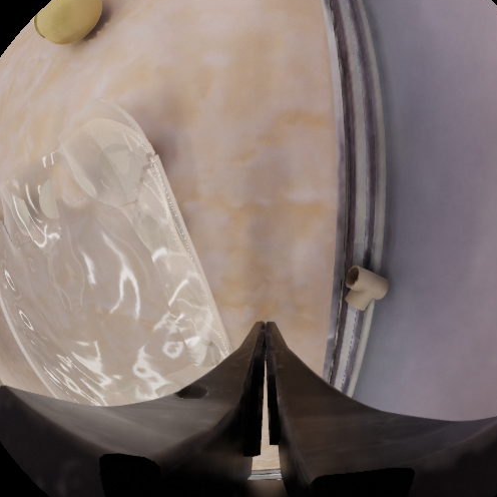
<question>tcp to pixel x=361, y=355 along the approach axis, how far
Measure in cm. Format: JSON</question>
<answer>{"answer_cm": 2.7}</answer>
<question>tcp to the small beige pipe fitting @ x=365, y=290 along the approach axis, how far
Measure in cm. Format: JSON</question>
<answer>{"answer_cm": 4.5}</answer>
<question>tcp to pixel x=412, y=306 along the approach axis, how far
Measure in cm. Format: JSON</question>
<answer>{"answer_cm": 1.8}</answer>
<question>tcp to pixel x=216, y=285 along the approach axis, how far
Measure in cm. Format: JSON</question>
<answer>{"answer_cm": 2.2}</answer>
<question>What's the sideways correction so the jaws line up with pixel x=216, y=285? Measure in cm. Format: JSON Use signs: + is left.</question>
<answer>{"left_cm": 2.9}</answer>
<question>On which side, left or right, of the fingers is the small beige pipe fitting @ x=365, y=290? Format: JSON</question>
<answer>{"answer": "right"}</answer>
